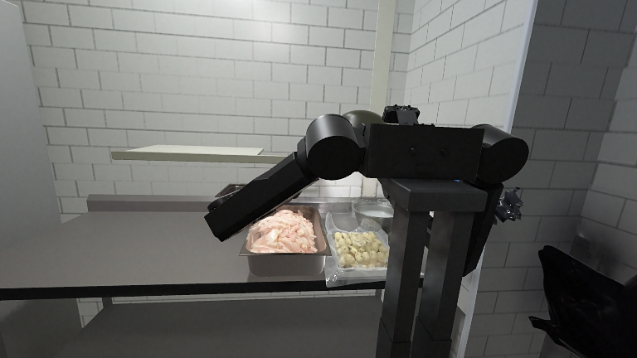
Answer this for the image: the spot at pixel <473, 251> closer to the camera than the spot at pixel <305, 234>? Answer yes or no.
Yes.
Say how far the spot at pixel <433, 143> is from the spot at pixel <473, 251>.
~39.5cm.
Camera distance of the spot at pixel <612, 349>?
~59.7cm.
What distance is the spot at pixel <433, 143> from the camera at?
~54.8cm.
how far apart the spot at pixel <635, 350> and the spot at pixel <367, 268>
~66.9cm.
